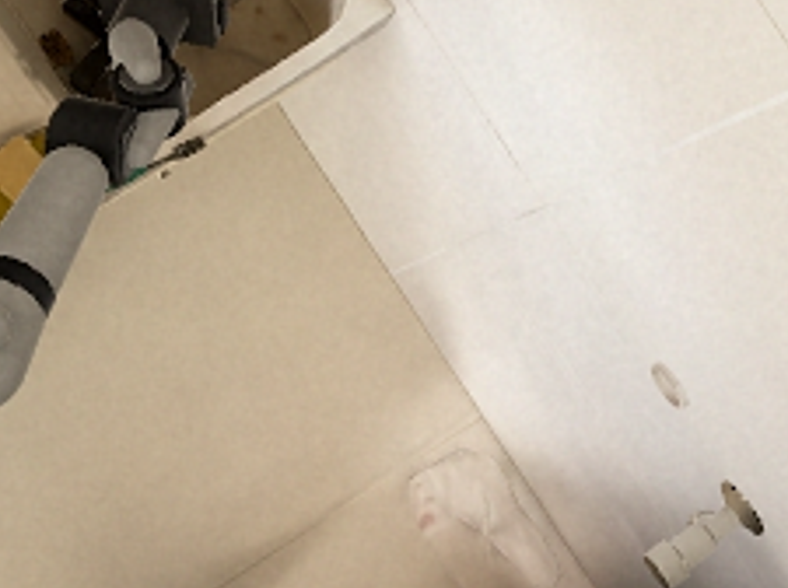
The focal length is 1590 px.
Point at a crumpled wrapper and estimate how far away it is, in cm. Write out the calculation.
Position in the image: (453, 498)
Edge pixels: (441, 560), (521, 510)
Apparent size = sqrt((521 - 441)^2 + (560 - 510)^2) = 94 px
True size: about 13.8 cm
Distance = focal length * true size / apparent size = 1590 * 13.8 / 94 = 233.4 cm
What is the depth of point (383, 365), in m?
2.34
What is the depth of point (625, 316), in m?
1.42
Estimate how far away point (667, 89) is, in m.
1.04
